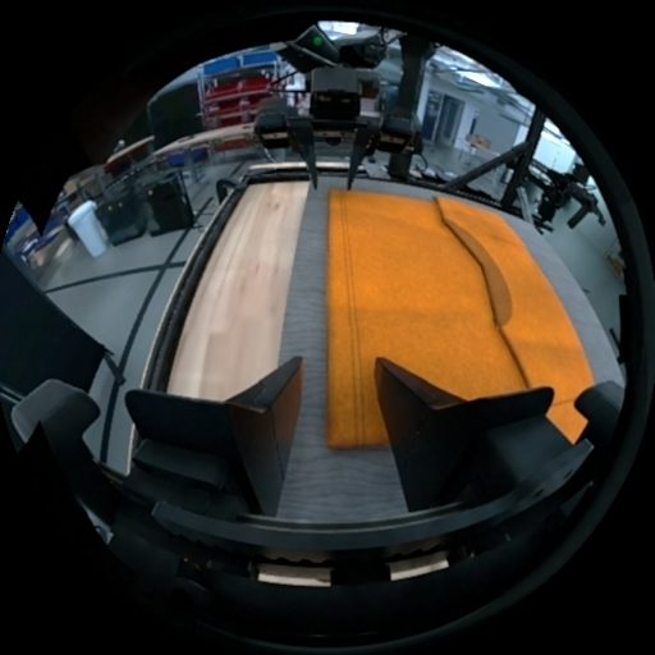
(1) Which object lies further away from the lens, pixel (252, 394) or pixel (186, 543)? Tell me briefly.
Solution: It would be pixel (252, 394).
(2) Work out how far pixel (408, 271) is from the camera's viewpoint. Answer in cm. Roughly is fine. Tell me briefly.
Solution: It's 17 centimetres away.
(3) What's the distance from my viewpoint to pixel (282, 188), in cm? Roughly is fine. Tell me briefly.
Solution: Maybe 44 centimetres.
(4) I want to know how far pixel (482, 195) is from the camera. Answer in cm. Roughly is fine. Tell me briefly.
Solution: Depth: 49 centimetres.
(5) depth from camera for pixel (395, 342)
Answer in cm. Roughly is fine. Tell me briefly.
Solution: Somewhere near 14 centimetres.
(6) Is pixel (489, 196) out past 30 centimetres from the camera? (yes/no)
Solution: Yes
